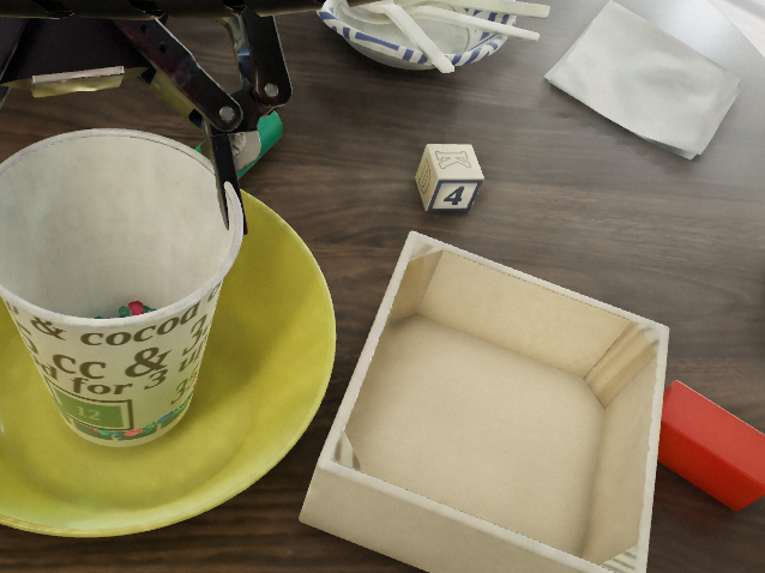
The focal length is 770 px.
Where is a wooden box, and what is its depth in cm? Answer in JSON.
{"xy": [528, 445], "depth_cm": 38.3}
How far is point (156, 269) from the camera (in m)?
0.335
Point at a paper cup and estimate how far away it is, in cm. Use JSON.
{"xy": [95, 243], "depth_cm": 32.0}
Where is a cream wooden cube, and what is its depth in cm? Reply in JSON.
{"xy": [441, 178], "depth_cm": 44.5}
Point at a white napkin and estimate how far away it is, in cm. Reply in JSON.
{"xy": [620, 74], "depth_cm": 57.1}
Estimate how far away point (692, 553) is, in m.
0.370
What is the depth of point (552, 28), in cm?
60.9
